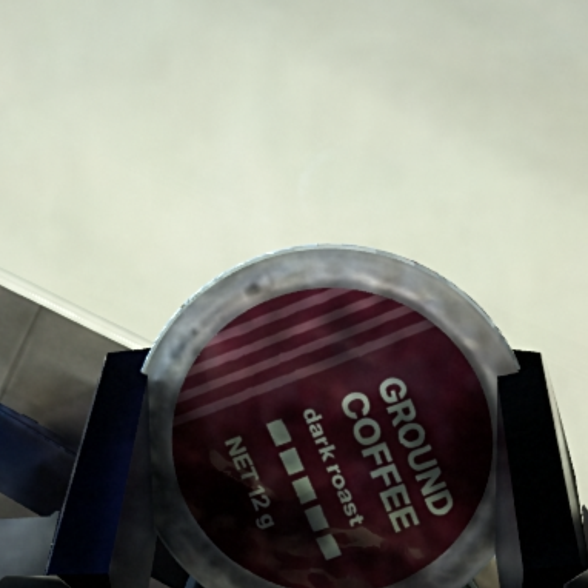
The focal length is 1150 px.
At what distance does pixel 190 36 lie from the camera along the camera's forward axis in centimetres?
34.7

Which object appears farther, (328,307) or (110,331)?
(110,331)

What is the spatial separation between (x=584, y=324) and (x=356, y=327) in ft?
0.750

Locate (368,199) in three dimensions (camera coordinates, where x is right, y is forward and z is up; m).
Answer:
(0.023, 0.353, 0.029)

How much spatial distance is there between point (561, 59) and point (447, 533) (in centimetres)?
22.9

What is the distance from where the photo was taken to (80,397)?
1.264 m

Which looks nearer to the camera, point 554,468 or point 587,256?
point 554,468

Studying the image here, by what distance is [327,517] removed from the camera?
5.78 inches

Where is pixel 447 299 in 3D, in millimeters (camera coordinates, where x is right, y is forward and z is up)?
(19, 142, -1)

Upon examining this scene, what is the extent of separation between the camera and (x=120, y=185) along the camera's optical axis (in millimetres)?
356

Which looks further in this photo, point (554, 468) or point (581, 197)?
point (581, 197)

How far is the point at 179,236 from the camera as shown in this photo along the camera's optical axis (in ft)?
1.172

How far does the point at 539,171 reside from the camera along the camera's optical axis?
0.349 metres

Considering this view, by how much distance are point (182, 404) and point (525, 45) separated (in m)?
0.232

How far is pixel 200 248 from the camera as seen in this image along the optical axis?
0.358 m

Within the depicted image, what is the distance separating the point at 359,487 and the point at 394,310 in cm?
2.3

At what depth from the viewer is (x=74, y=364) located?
125.8 centimetres

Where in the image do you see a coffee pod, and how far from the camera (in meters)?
[351,517], 0.146 meters
